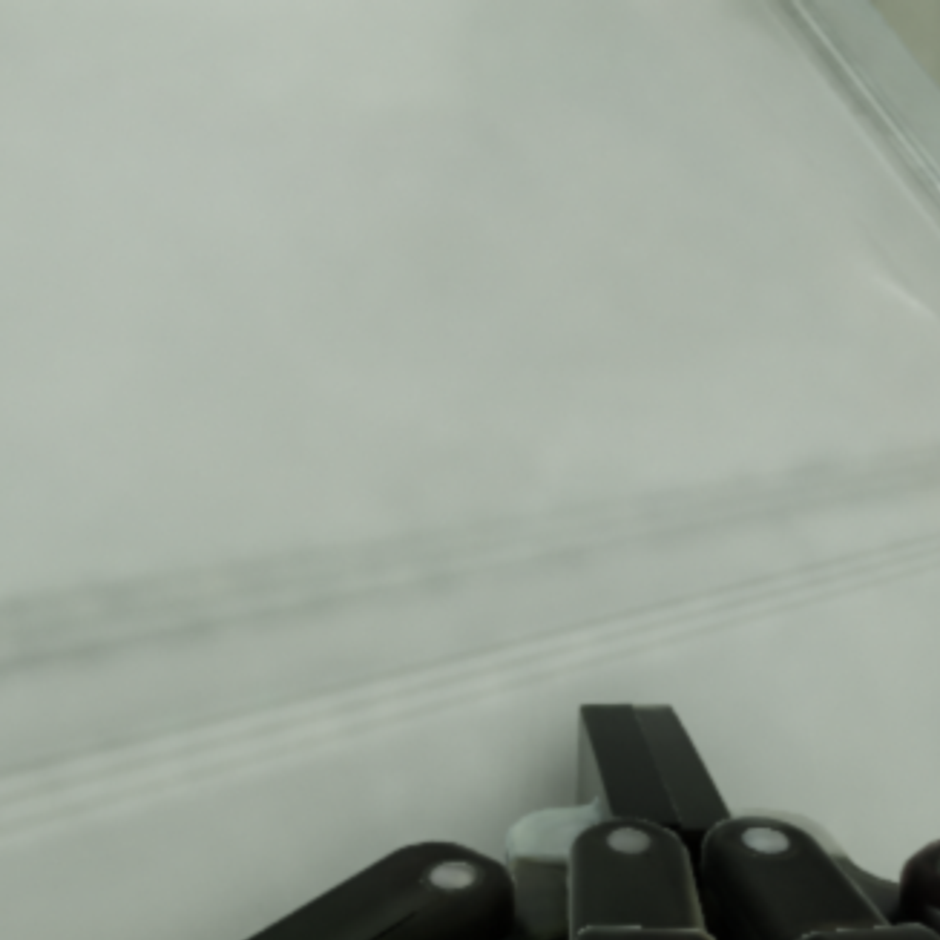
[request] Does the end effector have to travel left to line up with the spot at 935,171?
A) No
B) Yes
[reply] A)
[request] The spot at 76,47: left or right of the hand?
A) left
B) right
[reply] A)
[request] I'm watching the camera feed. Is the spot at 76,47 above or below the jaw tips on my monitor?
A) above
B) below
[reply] A)
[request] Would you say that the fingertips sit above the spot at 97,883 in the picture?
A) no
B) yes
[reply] B)
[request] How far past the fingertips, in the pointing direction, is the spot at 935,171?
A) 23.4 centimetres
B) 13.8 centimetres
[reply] A)
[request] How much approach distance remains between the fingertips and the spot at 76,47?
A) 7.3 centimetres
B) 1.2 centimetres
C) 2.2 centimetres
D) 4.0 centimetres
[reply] A)
